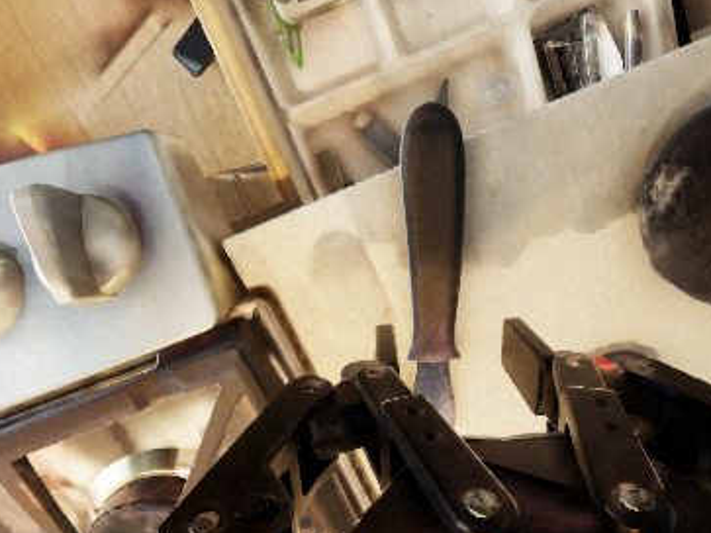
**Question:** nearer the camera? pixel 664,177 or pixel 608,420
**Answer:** Pixel 608,420.

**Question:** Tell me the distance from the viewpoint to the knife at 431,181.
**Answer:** 0.197 m.

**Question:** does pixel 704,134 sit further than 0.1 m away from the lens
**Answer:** Yep.

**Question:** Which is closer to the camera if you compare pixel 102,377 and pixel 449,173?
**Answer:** Pixel 449,173.

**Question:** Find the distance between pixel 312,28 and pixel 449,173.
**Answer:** 0.219 m.

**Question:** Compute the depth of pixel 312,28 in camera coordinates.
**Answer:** 0.342 m.

